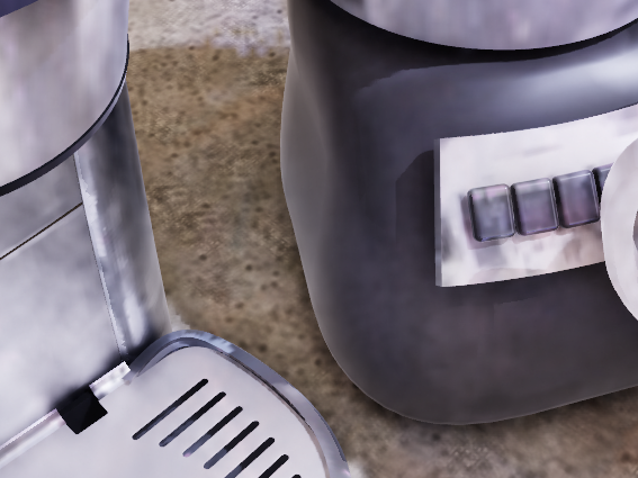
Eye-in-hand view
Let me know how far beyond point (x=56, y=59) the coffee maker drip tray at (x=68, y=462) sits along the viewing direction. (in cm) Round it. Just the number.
19
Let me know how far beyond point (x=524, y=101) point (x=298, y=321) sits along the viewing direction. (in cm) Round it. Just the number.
7
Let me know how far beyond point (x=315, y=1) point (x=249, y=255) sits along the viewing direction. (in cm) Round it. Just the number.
6
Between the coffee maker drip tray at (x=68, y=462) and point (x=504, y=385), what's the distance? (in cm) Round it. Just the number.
14
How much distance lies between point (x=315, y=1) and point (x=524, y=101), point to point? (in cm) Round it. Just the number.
8
